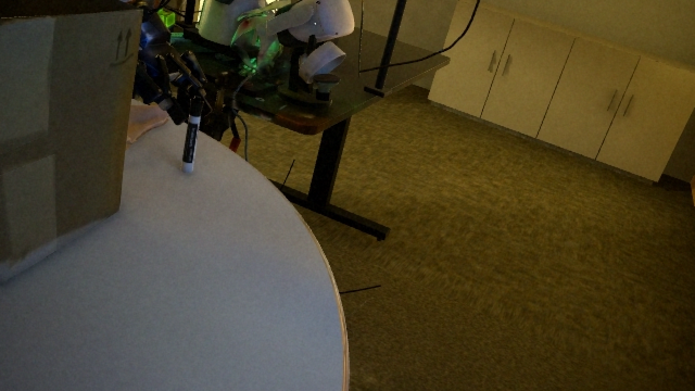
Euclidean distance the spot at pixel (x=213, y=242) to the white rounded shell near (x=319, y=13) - 60.3 cm
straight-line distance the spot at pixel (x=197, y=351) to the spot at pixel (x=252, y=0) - 96.6 cm
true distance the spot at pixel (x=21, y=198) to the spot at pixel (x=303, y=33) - 74.1 cm
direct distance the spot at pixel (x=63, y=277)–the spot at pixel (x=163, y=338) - 13.9 cm
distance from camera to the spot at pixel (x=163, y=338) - 62.8 cm
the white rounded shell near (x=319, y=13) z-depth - 123.4 cm
